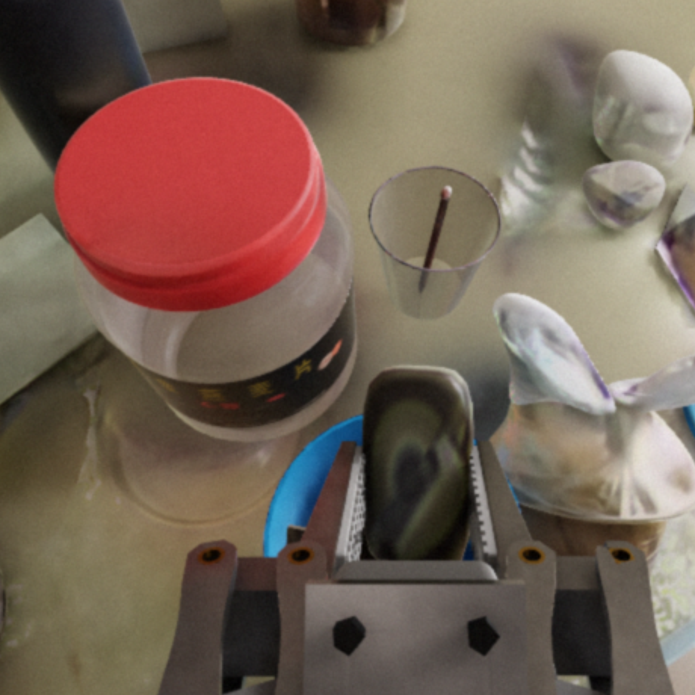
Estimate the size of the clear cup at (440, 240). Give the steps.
Physical size ≈ 10.2 cm
Opposite edges: (420, 167), (458, 303)
Apparent size = √((458 - 420)² + (303 - 167)²) = 141 px
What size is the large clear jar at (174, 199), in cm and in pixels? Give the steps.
Physical size ≈ 11.3 cm
Opposite edges: (66, 236), (318, 152)
Apparent size = √((318 - 66)² + (236 - 152)²) = 266 px
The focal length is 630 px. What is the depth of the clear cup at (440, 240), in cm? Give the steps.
Depth = focal length · physical size / apparent size = 630 · 10.2 / 141 = 45.6 cm
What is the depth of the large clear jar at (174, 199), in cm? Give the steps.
Depth = focal length · physical size / apparent size = 630 · 11.3 / 266 = 26.8 cm
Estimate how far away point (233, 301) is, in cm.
28.0
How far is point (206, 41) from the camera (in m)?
0.623
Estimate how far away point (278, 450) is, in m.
0.422
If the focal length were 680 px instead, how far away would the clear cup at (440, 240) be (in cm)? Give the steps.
Depth = focal length · physical size / apparent size = 680 · 10.2 / 141 = 49.2 cm
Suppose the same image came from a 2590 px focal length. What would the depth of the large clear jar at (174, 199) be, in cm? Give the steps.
Depth = focal length · physical size / apparent size = 2590 · 11.3 / 266 = 110.0 cm
